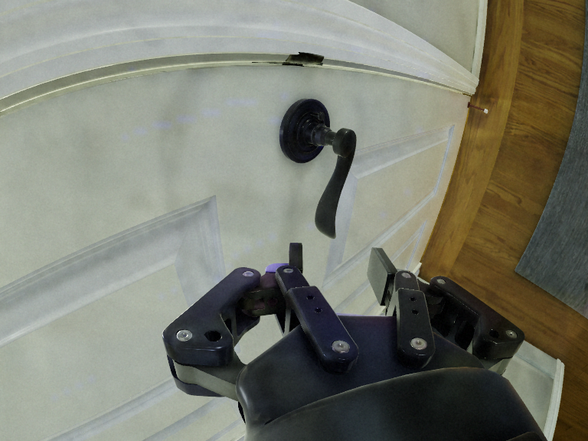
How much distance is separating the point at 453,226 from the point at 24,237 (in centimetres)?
125.5

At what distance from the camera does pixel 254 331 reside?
0.350m

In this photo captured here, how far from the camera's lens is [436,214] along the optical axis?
993 millimetres

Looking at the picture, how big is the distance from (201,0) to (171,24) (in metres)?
0.024

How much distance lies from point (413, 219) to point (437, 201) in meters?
0.290

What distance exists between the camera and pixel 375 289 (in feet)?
0.493

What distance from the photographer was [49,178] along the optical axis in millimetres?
109

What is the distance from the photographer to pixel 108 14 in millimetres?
86

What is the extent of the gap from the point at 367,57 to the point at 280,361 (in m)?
0.303

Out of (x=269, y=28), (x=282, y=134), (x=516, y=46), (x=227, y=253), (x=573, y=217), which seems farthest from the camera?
(x=573, y=217)

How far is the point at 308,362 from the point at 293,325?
29 mm

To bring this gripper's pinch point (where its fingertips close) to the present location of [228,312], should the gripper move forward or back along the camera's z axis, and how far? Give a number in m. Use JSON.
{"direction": "back", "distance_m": 0.077}

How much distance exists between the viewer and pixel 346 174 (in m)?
0.232

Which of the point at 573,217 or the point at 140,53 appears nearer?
the point at 140,53

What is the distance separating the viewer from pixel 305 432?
35 millimetres

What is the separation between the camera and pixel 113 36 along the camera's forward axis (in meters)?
0.095

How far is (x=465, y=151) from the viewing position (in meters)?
0.868

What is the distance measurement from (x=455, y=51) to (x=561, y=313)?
1137mm

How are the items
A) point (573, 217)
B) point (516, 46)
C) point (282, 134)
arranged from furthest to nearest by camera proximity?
point (573, 217)
point (516, 46)
point (282, 134)

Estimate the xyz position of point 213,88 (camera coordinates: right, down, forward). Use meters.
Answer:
(-0.057, -0.093, 0.166)

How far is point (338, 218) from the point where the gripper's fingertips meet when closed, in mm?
227

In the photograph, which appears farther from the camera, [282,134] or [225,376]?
[282,134]

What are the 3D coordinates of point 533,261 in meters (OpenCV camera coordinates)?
(0.969, 0.166, 0.757)

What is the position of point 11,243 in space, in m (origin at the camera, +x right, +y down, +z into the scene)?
(-0.179, 0.015, 0.098)

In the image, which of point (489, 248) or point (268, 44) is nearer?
point (268, 44)

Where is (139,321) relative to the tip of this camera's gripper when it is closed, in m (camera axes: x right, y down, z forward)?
(-0.167, 0.067, 0.029)

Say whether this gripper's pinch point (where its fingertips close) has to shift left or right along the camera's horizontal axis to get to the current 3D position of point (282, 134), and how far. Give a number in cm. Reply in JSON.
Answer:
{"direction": "left", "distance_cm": 3.7}
